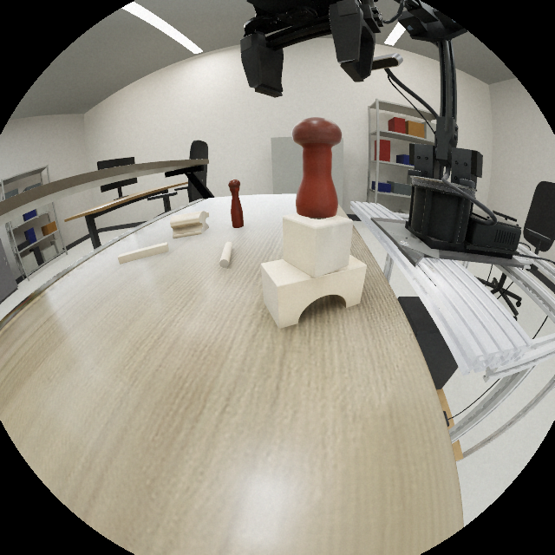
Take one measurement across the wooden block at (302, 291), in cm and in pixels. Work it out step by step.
True size ≈ 6.5 cm
Opposite edges: (263, 295), (363, 287)
Apparent size = √((363 - 263)² + (295 - 287)²) = 100 px
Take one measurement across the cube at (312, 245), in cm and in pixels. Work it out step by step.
True size ≈ 3.9 cm
Opposite edges: (283, 244), (350, 247)
Apparent size = √((350 - 283)² + (247 - 244)²) = 67 px
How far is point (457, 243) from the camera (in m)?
0.199
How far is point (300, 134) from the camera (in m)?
0.092
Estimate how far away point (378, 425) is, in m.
0.067
